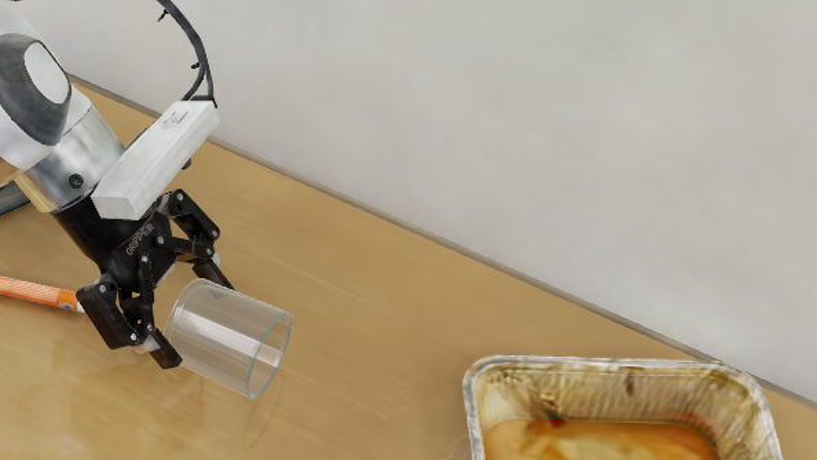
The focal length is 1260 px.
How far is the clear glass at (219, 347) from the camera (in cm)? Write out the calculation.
Physical size ≈ 7.8 cm
Edges: (207, 377), (244, 294)
Size in pixels = √((244 − 207)² + (377 − 294)²) = 91 px
Depth = focal length × physical size ÷ size in pixels = 1260 × 7.8 ÷ 91 = 108.0 cm
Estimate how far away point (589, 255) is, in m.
1.21
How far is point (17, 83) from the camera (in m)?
0.88
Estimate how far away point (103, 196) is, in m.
0.95
